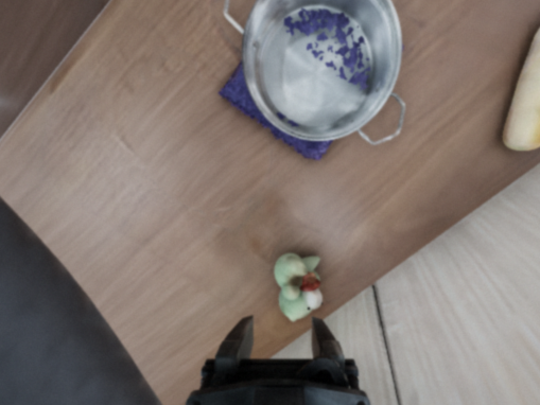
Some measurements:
Query: Compare the depth of the metal pot at (278, 73) and the light green toy at (294, 293); which is closer to the camera? Answer in a sentence.
Result: Out of the metal pot at (278, 73) and the light green toy at (294, 293), closest to the camera is the metal pot.
Query: Give the depth of point (537, 251) relative to the camera. Answer in a sentence.
Result: The depth at point (537, 251) is 13.2 centimetres.
Query: If you measured straight from point (442, 297) to the light green toy at (294, 293) with a ruler, what would you get? Answer in a sentence.
Result: In the real scene, point (442, 297) and the light green toy at (294, 293) are separated by 12.2 centimetres, point to point.
Query: In the actual world, the metal pot at (278, 73) is how far from point (255, 32)? Answer in a sentence.
Result: Taking depth into account, the metal pot at (278, 73) and point (255, 32) are 3.4 centimetres apart.
Query: Point (255, 32) or point (29, 195): which one is nearer the camera? Answer in a sentence.
Result: In the depth comparison of point (255, 32) and point (29, 195), the closer one is point (255, 32).
Query: I need the depth offset of point (442, 297) relative to point (311, 374), please. Answer in a sentence.
Result: Point (442, 297) is more remote from the camera than point (311, 374) by 3.3 centimetres.
Query: Depth to point (495, 357), please. Answer in a sentence.
Result: The z-distance from the camera to point (495, 357) is 11.8 centimetres.
